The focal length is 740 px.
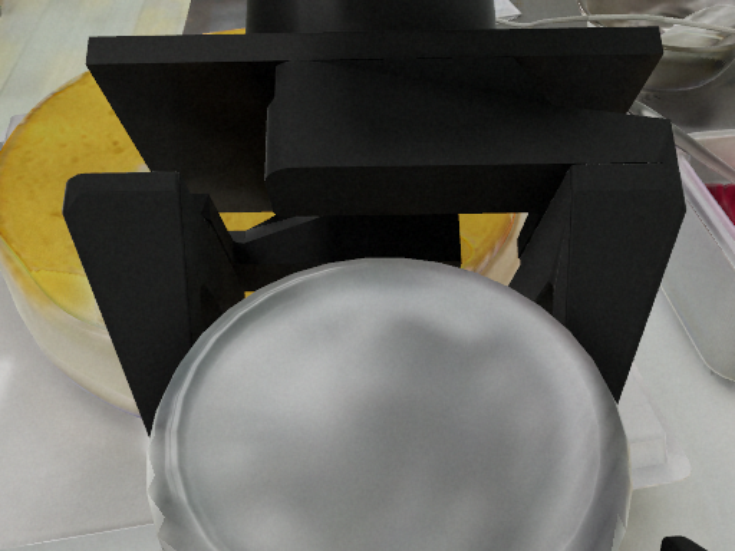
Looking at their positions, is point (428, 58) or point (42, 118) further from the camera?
point (42, 118)

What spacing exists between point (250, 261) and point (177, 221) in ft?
0.16

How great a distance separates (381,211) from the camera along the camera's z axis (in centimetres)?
14.0

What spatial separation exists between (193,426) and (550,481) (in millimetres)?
44

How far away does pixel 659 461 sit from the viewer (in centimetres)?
29.8

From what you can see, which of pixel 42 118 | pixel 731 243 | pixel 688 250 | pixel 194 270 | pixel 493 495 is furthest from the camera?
pixel 688 250

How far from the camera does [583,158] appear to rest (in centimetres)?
12.4

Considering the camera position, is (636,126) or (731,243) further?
(731,243)

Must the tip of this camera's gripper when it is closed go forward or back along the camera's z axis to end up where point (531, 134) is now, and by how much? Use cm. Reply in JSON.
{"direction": "forward", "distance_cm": 2.1}

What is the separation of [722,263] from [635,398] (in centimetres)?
19.9

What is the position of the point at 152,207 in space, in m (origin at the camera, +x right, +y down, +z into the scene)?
(-0.034, -0.011, 0.118)

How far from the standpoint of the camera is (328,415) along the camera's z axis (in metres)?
0.09

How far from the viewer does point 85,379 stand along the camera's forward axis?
0.29 m

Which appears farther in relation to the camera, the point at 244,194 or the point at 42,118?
the point at 42,118

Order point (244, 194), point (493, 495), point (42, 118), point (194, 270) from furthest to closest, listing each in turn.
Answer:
point (42, 118) → point (244, 194) → point (194, 270) → point (493, 495)

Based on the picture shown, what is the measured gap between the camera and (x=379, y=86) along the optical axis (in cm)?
13.0

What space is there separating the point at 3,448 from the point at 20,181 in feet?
0.37

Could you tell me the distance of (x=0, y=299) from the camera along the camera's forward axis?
34.8cm

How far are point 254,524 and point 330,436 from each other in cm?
1.4

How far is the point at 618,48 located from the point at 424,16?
0.118ft

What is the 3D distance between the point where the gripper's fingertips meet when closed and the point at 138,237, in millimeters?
65

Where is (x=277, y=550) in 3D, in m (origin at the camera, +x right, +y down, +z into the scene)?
(-0.010, 0.030, 0.081)

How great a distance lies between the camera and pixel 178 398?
9.5 cm

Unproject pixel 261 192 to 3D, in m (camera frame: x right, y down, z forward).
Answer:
(-0.026, -0.020, 0.181)

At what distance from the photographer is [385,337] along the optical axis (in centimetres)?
10.3

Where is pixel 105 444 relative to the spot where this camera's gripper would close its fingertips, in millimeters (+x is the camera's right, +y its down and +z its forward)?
(-105, 22, 184)

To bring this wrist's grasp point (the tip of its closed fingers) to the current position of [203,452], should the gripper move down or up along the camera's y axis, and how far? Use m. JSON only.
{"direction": "up", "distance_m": 0.023}
